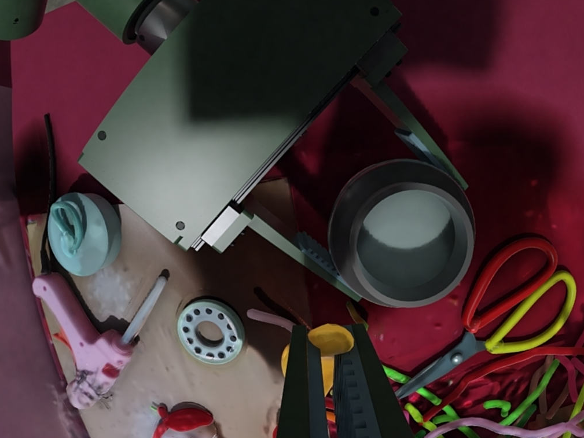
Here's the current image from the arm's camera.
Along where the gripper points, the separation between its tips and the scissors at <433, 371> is fourteen centimetres.
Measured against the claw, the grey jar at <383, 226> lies right.
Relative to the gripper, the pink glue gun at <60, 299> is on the left.
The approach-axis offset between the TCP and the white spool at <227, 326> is sixteen centimetres.
